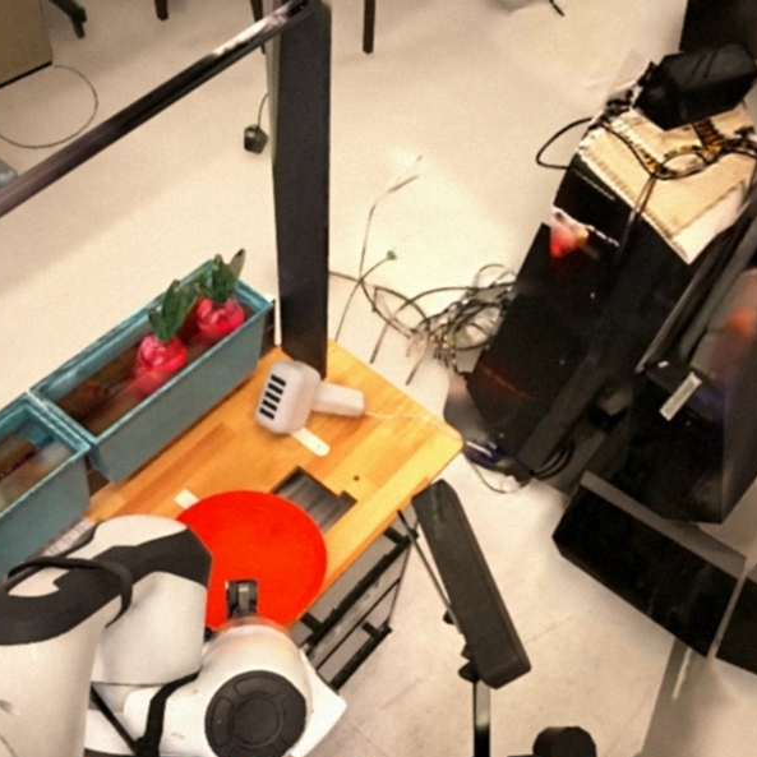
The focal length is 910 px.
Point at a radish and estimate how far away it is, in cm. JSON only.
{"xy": [213, 312], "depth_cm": 102.7}
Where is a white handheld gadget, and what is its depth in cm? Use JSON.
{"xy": [292, 395], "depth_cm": 109.8}
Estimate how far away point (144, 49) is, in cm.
236.2
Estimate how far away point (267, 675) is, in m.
0.625
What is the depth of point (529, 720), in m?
1.613
